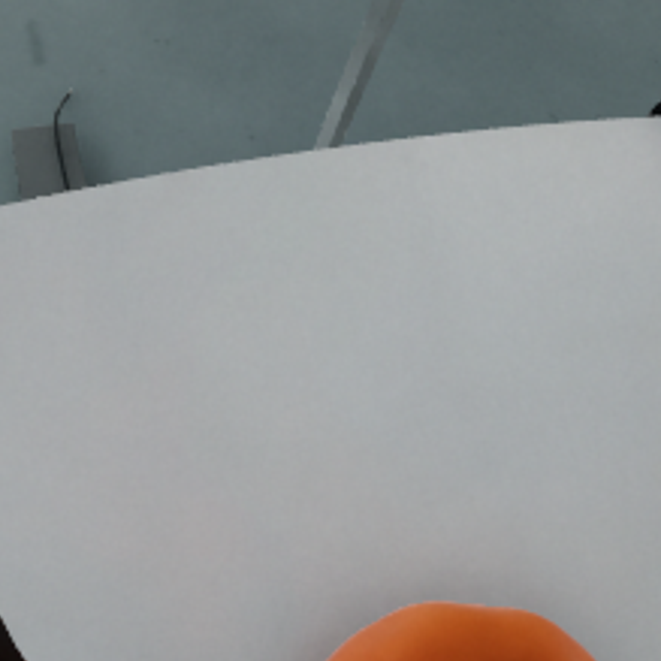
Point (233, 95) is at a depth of 1274 mm.
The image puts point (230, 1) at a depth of 1401 mm.
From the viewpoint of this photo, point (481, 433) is 209 mm away.
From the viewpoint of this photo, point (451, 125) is 1389 mm away.
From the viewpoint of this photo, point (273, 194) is 232 mm away.
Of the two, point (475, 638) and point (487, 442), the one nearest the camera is point (475, 638).
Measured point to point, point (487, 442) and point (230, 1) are 1419 mm apart.
